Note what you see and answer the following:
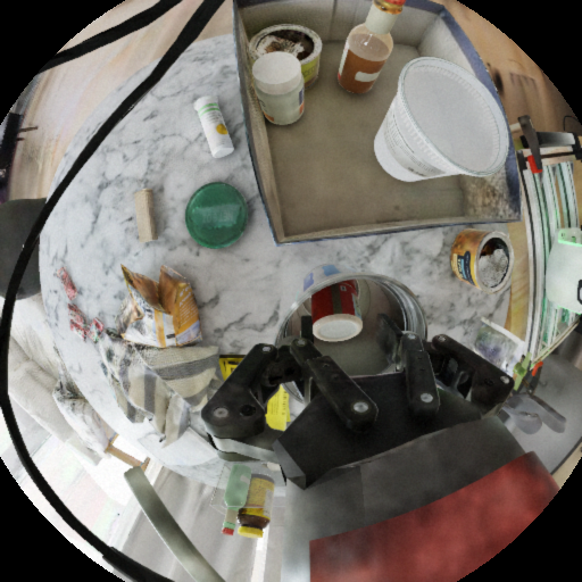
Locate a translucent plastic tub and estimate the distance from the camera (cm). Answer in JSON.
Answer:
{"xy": [451, 124], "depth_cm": 16.9}

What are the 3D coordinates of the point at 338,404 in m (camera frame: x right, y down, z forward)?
(0.016, 0.038, 0.070)

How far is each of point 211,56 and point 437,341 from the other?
0.448 metres

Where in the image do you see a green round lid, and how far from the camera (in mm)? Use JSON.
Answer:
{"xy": [223, 213], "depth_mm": 272}

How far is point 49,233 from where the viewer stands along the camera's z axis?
29.1 cm

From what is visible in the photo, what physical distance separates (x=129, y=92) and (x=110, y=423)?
0.785 metres

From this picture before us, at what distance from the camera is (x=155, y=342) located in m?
0.263

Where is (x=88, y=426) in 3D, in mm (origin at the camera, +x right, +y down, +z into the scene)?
(-1003, 671, 678)

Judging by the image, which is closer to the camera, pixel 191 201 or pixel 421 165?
pixel 421 165

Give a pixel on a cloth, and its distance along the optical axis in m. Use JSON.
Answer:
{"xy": [173, 379], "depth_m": 0.274}

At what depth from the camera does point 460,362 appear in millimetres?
93

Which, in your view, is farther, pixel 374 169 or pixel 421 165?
pixel 374 169

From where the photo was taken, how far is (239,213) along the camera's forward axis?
10.70 inches

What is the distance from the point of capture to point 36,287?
1.573ft

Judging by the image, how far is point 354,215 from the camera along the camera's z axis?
0.270m

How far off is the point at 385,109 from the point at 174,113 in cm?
29.9

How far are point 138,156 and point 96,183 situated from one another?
4.14 inches

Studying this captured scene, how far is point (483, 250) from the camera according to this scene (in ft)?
0.867

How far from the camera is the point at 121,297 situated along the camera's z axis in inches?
12.60

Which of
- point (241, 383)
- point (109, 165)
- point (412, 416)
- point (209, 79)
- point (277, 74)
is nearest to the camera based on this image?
point (412, 416)

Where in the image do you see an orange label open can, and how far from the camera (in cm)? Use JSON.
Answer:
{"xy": [468, 249], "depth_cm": 23.4}

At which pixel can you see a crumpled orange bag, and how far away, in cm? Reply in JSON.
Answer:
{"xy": [131, 325], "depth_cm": 25.9}
